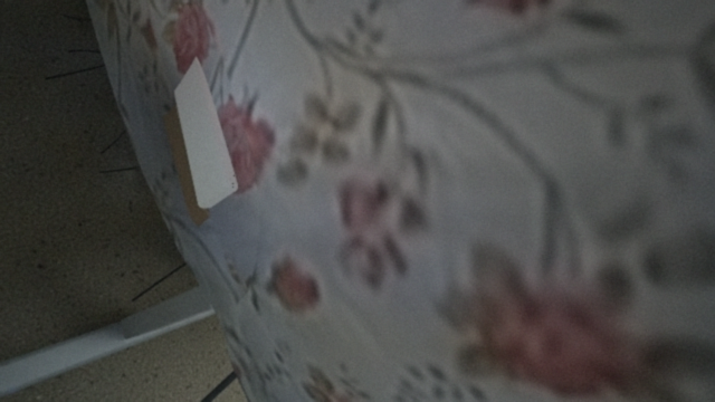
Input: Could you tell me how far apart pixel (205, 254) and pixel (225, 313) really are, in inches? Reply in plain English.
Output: The direct distance between pixel (205, 254) and pixel (225, 313) works out to 1.9 in.
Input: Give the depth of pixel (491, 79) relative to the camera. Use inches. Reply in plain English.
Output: The distance from the camera to pixel (491, 79) is 7.4 in.
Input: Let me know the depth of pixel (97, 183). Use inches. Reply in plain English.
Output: The depth of pixel (97, 183) is 45.8 in.
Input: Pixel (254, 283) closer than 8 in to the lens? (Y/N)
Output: N.
